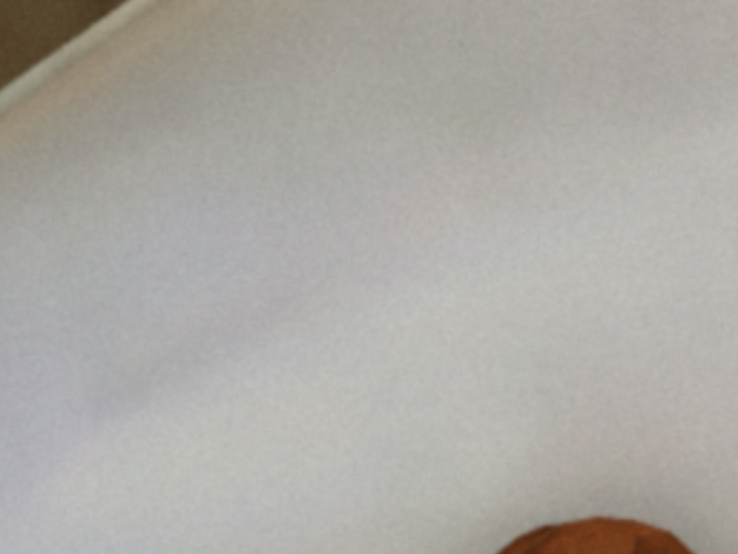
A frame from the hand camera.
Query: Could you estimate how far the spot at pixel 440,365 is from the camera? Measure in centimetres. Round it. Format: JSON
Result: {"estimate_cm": 15}
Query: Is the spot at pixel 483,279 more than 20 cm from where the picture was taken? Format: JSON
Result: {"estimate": false}
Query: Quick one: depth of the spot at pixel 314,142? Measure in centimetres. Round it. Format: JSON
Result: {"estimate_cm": 14}
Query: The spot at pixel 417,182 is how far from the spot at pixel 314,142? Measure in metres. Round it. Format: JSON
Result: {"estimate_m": 0.01}
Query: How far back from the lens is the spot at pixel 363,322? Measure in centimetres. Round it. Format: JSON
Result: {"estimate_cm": 15}
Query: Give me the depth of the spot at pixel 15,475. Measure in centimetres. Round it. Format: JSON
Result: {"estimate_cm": 15}
